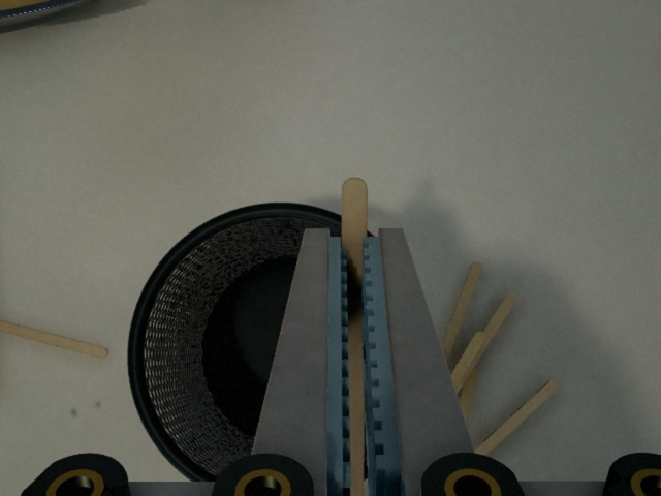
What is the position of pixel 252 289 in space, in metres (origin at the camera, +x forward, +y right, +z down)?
(0.326, -0.033, 0.018)

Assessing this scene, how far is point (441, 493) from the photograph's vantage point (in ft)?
0.267

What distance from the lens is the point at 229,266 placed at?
29.3 centimetres

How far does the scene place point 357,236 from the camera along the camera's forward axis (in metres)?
0.143

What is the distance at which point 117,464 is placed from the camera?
0.085 m

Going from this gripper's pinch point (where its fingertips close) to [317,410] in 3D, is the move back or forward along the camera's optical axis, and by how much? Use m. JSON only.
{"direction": "back", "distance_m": 0.047}

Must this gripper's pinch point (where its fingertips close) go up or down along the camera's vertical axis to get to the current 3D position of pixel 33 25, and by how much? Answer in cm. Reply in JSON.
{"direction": "up", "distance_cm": 10.9}

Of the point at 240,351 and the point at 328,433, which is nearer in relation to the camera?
the point at 328,433

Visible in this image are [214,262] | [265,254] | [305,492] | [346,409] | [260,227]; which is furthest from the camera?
[265,254]

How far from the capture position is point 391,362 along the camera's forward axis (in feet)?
0.360

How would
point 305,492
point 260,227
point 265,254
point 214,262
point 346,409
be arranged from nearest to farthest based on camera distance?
point 305,492 < point 346,409 < point 260,227 < point 214,262 < point 265,254

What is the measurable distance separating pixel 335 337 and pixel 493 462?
0.121 ft

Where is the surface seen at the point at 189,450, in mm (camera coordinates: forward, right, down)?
(235, -43, 62)

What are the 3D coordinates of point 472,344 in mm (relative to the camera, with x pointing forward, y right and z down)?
(316, 59, 40)

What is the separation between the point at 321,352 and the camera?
11.1 cm

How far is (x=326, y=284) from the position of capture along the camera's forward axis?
12.7 cm

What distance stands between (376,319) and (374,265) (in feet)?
0.054

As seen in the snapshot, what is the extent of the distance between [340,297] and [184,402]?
0.512 ft

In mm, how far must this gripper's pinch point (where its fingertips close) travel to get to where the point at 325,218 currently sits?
84

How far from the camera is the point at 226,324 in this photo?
12.76 inches

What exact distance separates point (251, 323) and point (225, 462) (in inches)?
3.33

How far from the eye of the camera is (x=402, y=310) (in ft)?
0.395

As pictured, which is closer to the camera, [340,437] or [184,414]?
[340,437]

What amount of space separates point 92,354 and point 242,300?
6.7 centimetres

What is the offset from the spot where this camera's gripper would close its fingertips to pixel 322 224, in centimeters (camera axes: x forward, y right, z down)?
(8.4, -0.7, -1.5)

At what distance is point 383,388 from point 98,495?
0.134ft
